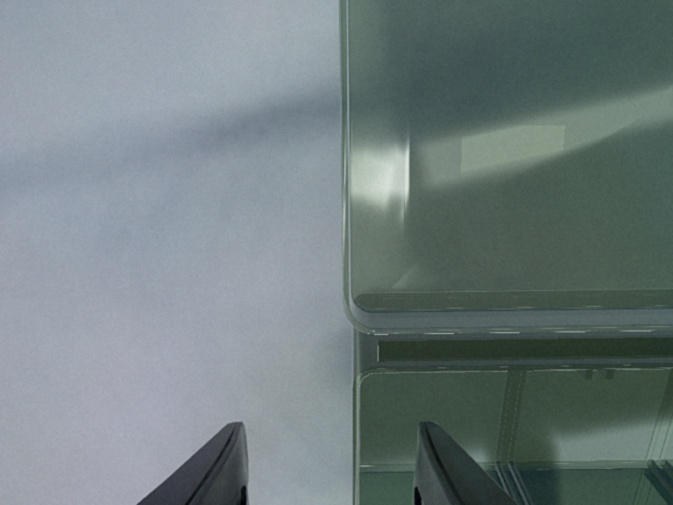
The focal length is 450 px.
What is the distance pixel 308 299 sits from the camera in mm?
128

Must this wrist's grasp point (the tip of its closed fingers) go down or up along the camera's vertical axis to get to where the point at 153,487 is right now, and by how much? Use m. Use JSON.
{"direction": "down", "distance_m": 0.038}

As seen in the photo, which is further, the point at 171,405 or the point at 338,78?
the point at 171,405

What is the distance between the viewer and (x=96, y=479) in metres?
0.151

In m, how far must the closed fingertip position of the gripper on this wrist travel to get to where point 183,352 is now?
0.060

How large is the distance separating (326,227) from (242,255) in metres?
0.024

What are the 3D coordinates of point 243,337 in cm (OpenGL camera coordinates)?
(-2.7, -2.5, -13.2)

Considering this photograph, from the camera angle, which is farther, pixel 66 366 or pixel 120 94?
pixel 66 366

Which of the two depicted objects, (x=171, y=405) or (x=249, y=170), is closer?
(x=249, y=170)

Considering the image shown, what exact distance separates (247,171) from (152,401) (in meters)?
0.079

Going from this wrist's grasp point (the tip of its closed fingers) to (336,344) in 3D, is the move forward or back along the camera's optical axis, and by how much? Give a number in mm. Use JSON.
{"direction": "forward", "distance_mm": 40}

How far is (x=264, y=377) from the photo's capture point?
0.450 ft

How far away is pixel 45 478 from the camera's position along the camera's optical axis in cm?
15.0

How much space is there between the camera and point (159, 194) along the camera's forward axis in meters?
0.118

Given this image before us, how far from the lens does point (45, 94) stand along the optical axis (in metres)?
0.109

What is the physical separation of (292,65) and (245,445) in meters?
0.086

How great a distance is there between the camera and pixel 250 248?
123 mm

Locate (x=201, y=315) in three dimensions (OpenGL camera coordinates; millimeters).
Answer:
(-39, -18, -130)

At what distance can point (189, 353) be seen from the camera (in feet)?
0.440

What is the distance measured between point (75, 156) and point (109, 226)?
0.019 meters

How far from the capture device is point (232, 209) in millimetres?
119

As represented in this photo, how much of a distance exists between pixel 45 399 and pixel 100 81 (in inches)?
3.83

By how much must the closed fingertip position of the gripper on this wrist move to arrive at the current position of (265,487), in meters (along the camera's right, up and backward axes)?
(-0.022, -0.038, -0.058)

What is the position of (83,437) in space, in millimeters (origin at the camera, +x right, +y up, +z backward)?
(-81, -59, -145)
